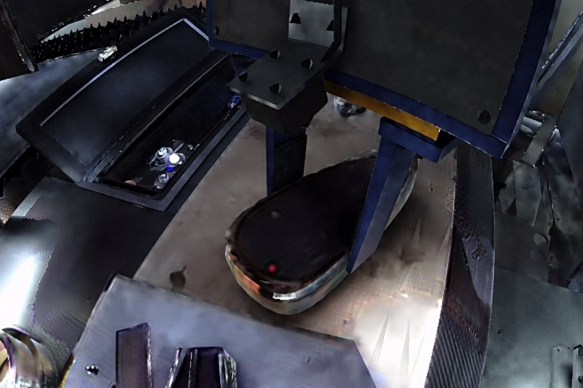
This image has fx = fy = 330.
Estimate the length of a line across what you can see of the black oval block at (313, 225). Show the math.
Physical size ≈ 6.4 cm
Edges: (290, 183), (343, 278)
Apparent size = √((343 - 290)² + (278 - 183)²) = 109 px
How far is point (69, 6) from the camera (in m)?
0.50
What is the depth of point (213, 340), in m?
0.18
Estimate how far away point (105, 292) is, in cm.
20.6
